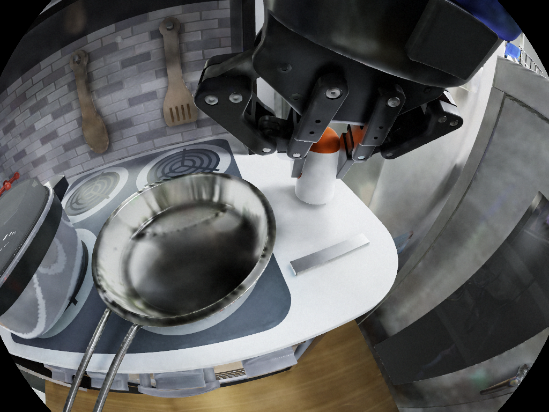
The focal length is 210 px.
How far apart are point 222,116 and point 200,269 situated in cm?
9.0

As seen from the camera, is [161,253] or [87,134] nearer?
[161,253]

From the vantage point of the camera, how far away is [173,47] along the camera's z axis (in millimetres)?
184

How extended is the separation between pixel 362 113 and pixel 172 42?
0.247 m

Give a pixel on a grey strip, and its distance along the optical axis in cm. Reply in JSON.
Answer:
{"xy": [343, 252], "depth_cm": 12.9}

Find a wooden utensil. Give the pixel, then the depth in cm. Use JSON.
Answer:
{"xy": [98, 144], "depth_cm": 21.8}

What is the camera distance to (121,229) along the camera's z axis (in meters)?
0.126

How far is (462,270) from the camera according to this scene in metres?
0.282

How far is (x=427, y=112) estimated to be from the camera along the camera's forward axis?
0.262 feet

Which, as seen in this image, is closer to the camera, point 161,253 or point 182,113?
point 161,253

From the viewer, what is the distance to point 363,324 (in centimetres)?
67.8

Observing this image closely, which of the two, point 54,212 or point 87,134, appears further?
point 87,134

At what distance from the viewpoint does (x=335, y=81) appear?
61 mm

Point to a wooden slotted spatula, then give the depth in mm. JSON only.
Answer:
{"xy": [176, 97], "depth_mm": 227}

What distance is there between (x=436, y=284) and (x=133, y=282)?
538 millimetres

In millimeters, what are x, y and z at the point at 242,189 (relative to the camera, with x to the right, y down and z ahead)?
(-23, -12, 148)

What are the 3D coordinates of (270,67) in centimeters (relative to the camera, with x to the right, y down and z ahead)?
(-0.1, -4.8, 6.2)

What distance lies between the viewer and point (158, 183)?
0.150 meters

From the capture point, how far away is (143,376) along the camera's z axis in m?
0.142

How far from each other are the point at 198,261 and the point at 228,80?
105mm

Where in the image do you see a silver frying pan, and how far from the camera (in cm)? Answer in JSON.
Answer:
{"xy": [200, 253], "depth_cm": 13.0}
